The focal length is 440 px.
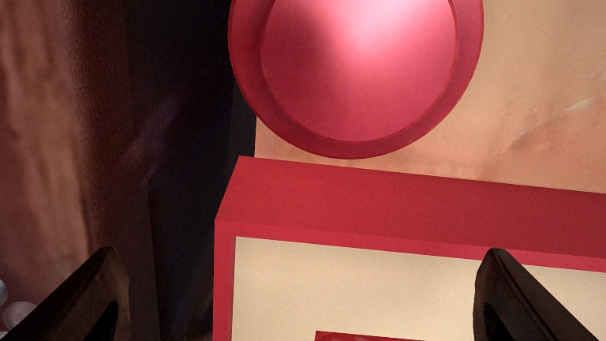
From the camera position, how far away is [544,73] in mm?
187

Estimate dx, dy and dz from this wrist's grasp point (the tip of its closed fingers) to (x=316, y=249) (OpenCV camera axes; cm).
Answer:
(0.6, 0.7, 6.5)

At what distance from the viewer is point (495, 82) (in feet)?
0.62

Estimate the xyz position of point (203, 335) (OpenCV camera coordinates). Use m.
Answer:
(-0.115, 0.191, 0.514)

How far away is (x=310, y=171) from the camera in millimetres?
196

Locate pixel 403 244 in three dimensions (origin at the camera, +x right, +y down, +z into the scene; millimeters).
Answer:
(36, 26, 157)

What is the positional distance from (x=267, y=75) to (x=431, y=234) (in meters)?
0.08

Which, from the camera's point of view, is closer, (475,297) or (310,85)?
(475,297)

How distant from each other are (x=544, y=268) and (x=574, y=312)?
0.03 m

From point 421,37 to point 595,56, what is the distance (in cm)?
8.9

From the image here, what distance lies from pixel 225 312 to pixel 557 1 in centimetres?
17.9

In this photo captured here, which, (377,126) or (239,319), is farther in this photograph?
(239,319)

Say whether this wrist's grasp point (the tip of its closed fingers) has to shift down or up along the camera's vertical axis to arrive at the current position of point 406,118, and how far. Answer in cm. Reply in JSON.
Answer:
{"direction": "up", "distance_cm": 4.3}

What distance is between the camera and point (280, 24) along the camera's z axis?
0.483ft

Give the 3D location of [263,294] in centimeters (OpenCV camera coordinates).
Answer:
(-1.7, 5.2, 18.3)

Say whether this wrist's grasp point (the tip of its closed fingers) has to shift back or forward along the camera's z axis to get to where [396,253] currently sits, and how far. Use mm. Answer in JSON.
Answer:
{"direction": "forward", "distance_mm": 65}

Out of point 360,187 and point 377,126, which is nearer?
point 377,126

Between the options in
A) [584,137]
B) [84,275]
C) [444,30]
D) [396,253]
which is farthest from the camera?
[584,137]

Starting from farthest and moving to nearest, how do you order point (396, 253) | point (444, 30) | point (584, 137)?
point (584, 137), point (396, 253), point (444, 30)

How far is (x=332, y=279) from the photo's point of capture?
0.18m

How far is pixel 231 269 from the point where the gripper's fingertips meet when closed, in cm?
6.7

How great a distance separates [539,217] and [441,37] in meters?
0.09

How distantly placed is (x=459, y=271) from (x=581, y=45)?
105 millimetres

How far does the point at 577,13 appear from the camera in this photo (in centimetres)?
17.6

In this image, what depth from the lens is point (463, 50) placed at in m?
0.17

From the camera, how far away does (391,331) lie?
0.625 feet

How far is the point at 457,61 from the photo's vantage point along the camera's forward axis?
16.6 centimetres
